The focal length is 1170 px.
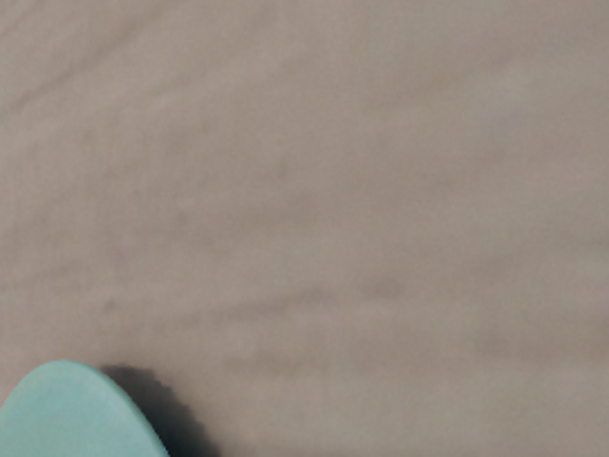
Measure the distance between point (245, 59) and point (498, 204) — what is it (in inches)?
3.40

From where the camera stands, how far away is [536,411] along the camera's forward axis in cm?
14.4

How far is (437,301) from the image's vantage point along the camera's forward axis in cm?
16.4

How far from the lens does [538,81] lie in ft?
0.479

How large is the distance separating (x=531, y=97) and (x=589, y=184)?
0.053 feet

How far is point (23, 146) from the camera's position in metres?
0.367

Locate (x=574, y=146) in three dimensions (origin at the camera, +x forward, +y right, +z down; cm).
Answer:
(14.0, 3.3, -1.0)

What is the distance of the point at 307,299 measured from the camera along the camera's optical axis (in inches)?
7.80

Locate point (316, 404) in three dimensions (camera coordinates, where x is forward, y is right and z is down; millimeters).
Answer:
(194, 2, 29)

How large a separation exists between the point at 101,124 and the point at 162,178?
0.047 m

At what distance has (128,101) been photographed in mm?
283

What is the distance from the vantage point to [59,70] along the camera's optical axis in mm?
336

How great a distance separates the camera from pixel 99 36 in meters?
0.305

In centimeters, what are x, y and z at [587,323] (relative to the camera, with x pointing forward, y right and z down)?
(13.6, 3.3, 1.1)

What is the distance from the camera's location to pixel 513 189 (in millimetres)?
150
